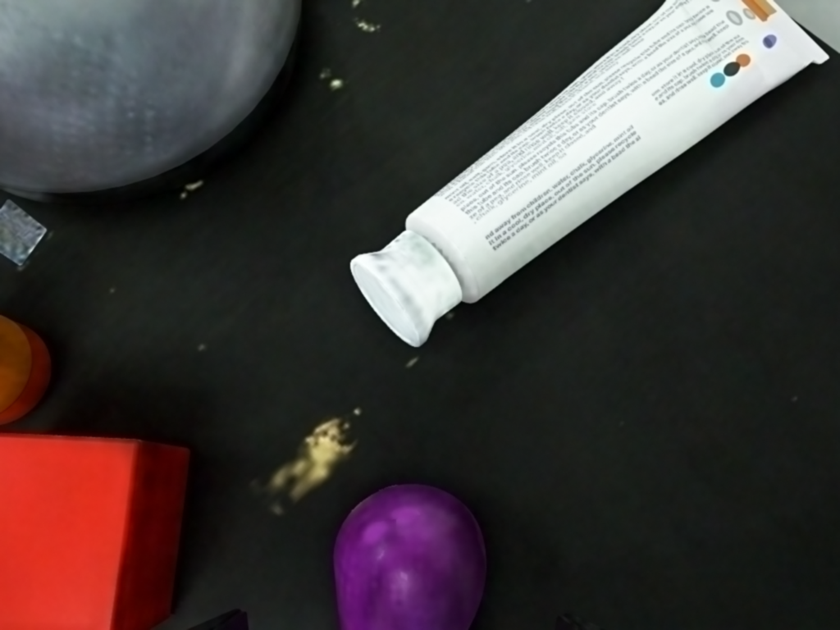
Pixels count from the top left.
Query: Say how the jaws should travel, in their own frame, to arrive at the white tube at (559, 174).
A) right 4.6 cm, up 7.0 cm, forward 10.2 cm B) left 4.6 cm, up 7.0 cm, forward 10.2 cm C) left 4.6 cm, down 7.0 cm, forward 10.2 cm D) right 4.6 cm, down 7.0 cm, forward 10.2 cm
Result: A)
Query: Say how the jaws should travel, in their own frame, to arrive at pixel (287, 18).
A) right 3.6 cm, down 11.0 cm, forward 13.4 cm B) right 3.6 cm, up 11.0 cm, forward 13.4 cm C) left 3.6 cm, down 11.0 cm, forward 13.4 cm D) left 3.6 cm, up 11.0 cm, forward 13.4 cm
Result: D)
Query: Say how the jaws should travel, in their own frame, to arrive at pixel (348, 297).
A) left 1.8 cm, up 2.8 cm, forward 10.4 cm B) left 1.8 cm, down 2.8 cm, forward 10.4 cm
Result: A)
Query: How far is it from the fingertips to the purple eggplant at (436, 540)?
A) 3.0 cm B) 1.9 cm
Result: A)
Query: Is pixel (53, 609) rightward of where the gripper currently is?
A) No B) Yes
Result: A)
